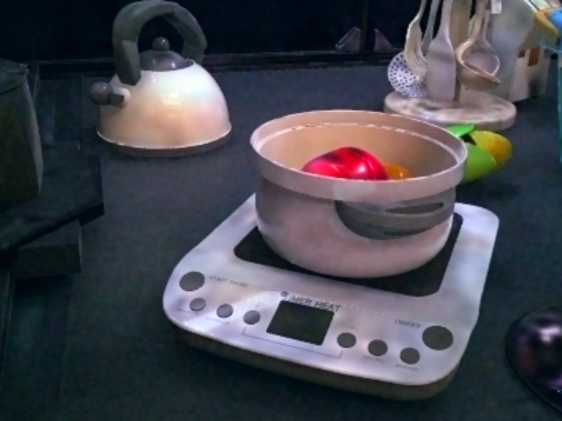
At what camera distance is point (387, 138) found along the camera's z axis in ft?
1.39

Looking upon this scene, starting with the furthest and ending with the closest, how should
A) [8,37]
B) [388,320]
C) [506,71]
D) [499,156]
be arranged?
[8,37], [506,71], [499,156], [388,320]

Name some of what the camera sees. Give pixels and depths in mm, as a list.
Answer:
- round pot (413, 216): 313 mm
- toy ladle (468, 72): 690 mm
- white toy kettle (127, 123): 601 mm

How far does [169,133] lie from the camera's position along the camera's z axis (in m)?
0.60

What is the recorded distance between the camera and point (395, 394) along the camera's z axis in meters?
0.31

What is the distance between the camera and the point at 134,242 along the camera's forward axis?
46.4 cm

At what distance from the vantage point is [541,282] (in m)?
0.43

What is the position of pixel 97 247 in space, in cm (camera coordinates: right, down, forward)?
(-12.0, 2.4, 45.6)

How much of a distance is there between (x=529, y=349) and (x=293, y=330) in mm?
122

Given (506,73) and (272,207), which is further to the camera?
(506,73)

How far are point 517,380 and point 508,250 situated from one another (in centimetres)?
14.2

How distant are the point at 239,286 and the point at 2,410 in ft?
0.40

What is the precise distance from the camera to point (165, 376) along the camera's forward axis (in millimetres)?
338

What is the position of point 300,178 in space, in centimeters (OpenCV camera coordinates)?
(0.9, -1.5, 33.2)

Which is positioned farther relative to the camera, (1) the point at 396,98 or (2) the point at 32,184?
(1) the point at 396,98

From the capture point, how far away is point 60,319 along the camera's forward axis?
15.02 inches

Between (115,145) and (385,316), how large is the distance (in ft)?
1.19

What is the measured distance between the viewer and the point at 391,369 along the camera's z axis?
0.31 m
